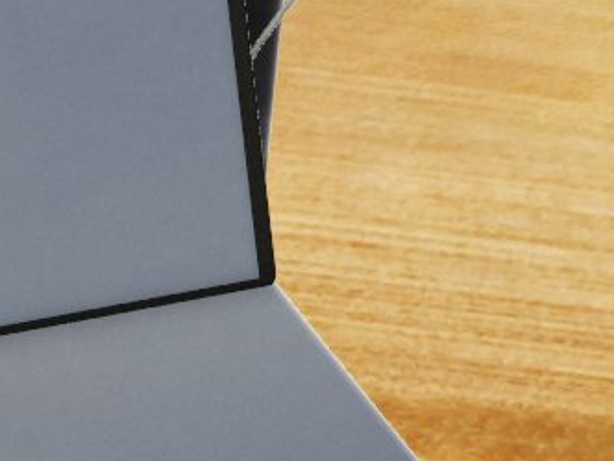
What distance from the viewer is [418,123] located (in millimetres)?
4335

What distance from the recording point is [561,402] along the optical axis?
3919 mm

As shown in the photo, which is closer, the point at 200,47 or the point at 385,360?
the point at 200,47

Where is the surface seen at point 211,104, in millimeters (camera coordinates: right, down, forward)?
(-50, -67, 2201)

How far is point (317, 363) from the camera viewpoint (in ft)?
7.115

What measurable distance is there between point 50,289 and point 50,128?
0.085 m

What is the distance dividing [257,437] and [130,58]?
218 millimetres

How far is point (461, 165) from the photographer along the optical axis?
168.08 inches

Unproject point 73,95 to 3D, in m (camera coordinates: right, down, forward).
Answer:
(-0.122, -0.070, 2.168)

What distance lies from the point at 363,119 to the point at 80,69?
2173 millimetres

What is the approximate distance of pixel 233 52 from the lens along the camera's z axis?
7.230 feet

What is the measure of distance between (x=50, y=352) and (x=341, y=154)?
6.968ft

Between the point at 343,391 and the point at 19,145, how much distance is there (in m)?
0.211

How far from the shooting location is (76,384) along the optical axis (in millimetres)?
2136

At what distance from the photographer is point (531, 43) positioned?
449.5 cm

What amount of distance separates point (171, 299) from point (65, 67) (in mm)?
138

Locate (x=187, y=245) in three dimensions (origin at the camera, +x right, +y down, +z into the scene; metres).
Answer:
(-0.063, 0.008, 2.205)

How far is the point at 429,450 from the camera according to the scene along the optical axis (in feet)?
12.589

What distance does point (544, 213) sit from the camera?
165.43 inches

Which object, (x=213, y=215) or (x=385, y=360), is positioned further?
(x=385, y=360)
